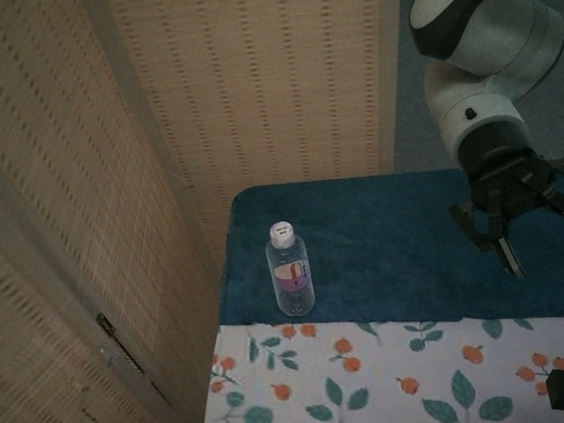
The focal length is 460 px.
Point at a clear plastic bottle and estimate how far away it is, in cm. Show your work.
Location: (288, 274)
Opposite edges: (272, 280), (309, 272)
Span in pixels = sqrt((309 - 272)**2 + (280 - 272)**2) = 38 px
True span ~ 5.5 cm
Depth = focal length * true span / span in pixels = 460 * 5.5 / 38 = 66.6 cm
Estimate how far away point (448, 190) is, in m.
0.841
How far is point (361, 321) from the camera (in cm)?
68.3
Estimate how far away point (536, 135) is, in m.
2.014
